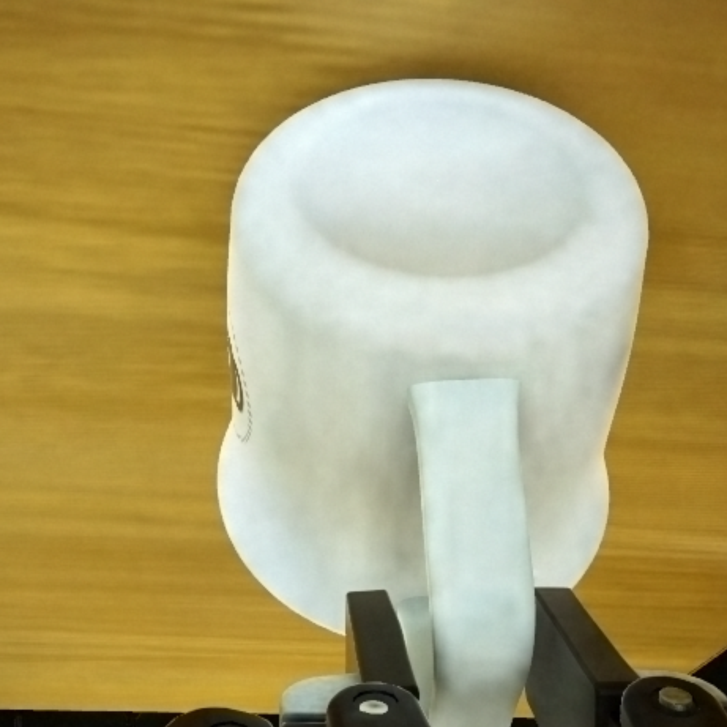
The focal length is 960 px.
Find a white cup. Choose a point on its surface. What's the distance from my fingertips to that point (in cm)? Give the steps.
Where the fingertips would meet: at (454, 641), depth ≈ 16.8 cm
White cup: at (407, 249), depth ≈ 16.0 cm
Forward = object depth − fingertip depth = 16.0 − 16.8 = -0.8 cm
Right of the fingertips ≈ -0.9 cm
Down from the fingertips ≈ -6.7 cm
Total distance = √(forward² + right² + down²) = √((-0.8)² + (-0.9)² + (-6.7)²) = 6.8 cm
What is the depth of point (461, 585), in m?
0.146
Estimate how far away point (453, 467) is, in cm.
15.1
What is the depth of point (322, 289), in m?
0.155
